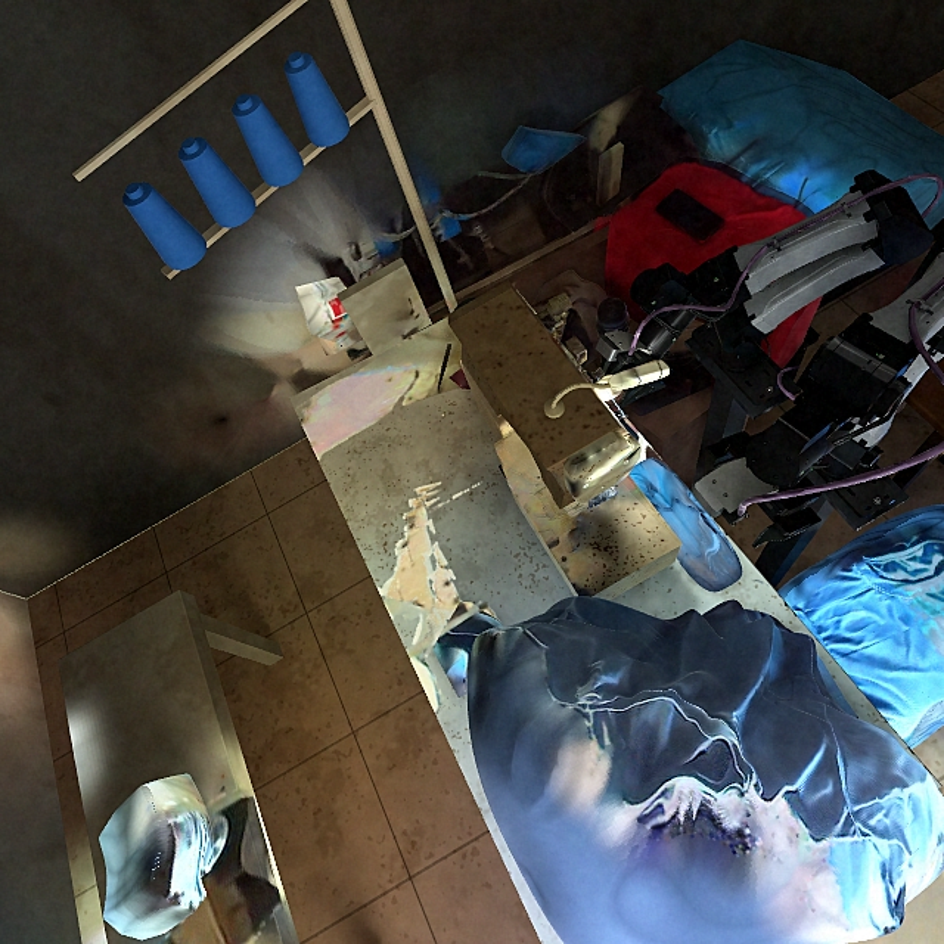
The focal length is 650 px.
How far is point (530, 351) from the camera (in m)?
0.942
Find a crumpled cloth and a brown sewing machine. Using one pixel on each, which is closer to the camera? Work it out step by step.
Crumpled cloth: pixel (158, 851), depth ≈ 115.3 cm
Brown sewing machine: pixel (620, 543), depth ≈ 104.3 cm
Compare the depths: 104.3 < 115.3
Closer: brown sewing machine
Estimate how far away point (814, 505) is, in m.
1.217
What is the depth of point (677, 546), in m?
1.024
